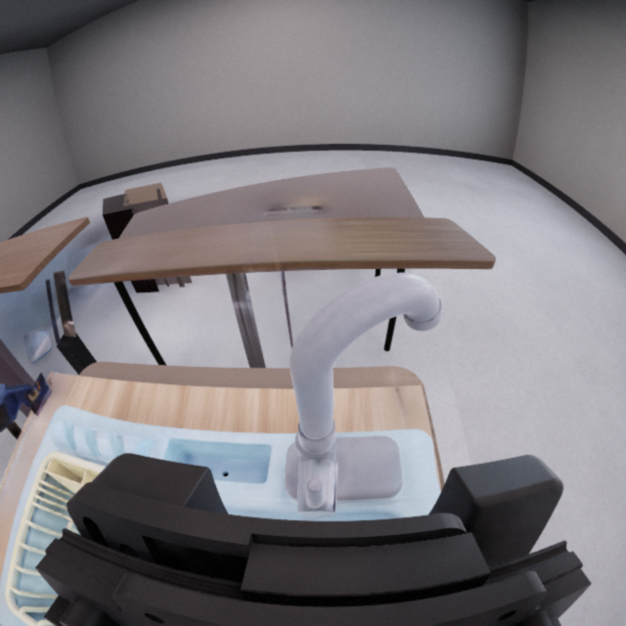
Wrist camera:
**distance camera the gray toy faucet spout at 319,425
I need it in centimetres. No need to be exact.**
16 centimetres

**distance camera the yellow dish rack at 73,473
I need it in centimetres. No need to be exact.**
23 centimetres

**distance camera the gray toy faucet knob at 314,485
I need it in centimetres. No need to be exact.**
13 centimetres

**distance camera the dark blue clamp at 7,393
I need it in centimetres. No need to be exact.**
28 centimetres

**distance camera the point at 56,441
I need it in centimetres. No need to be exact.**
22 centimetres

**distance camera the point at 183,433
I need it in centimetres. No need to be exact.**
24 centimetres

